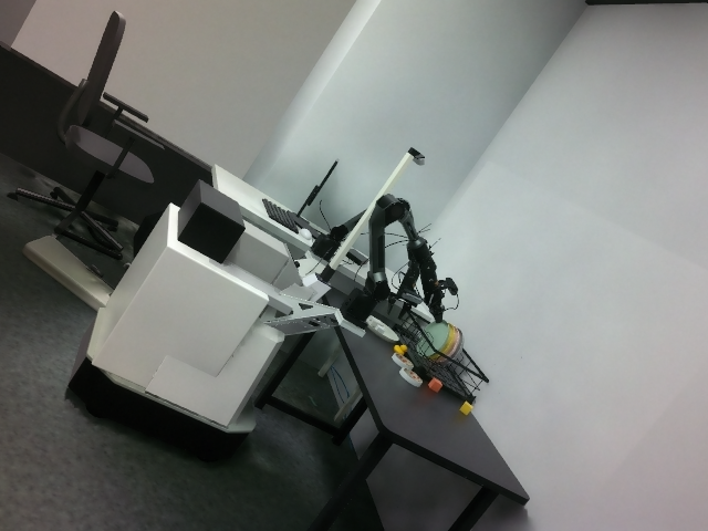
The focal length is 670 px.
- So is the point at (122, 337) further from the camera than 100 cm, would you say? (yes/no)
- Yes.
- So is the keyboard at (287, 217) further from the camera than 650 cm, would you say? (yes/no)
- No.
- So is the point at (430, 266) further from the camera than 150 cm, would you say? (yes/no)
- Yes.
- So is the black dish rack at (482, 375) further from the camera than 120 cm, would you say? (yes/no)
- Yes.
